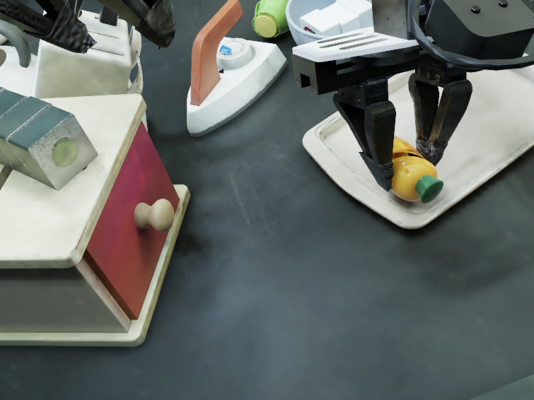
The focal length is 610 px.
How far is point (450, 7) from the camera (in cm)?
33.1
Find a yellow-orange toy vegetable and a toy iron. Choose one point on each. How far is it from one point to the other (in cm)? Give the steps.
Yellow-orange toy vegetable: at (417, 171), depth ≈ 45.1 cm
Toy iron: at (224, 95), depth ≈ 57.3 cm
Difference in the image plane ≈ 18.2 cm
Depth difference = 57.3 - 45.1 = 12.2 cm
Total distance = √(difference in the image plane² + depth difference²) = √(18.2² + 12.2²) = 21.9 cm
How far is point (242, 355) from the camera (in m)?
0.420
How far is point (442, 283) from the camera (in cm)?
43.5
